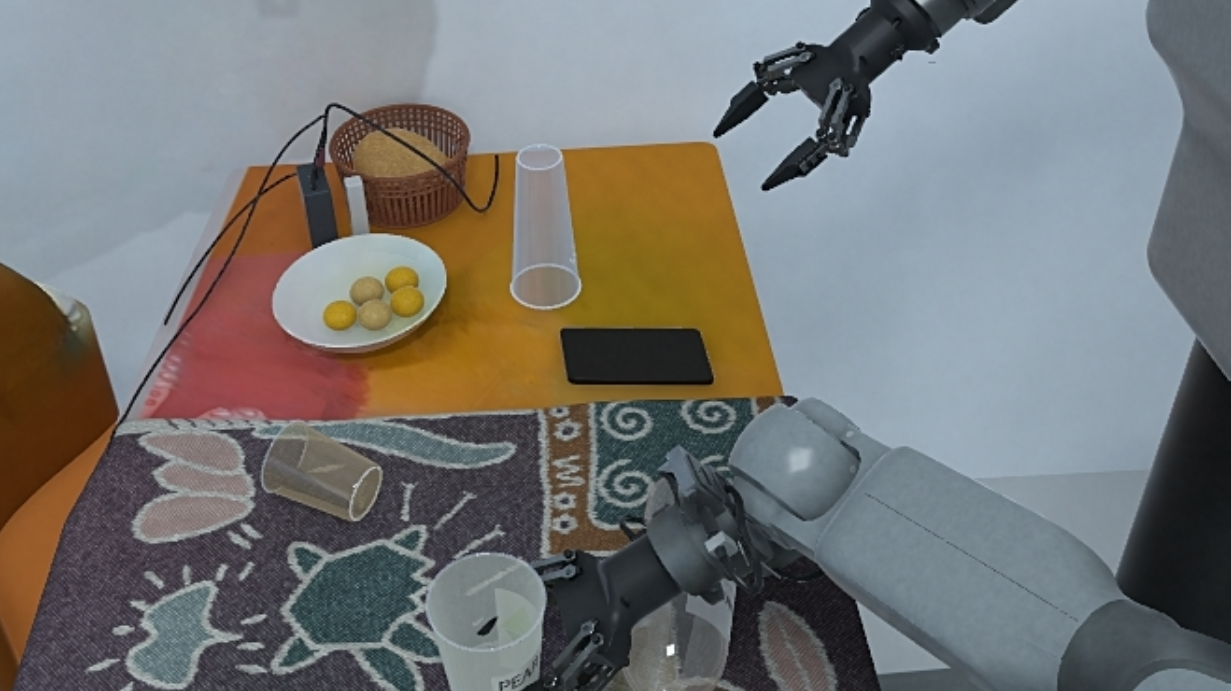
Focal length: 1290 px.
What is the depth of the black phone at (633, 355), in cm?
133.4
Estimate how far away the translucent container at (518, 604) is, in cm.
90.7
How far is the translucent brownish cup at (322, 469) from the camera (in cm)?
118.2
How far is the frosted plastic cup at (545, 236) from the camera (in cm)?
146.0
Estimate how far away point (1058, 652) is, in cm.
67.5
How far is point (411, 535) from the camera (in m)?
1.164
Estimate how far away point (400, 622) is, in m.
1.087
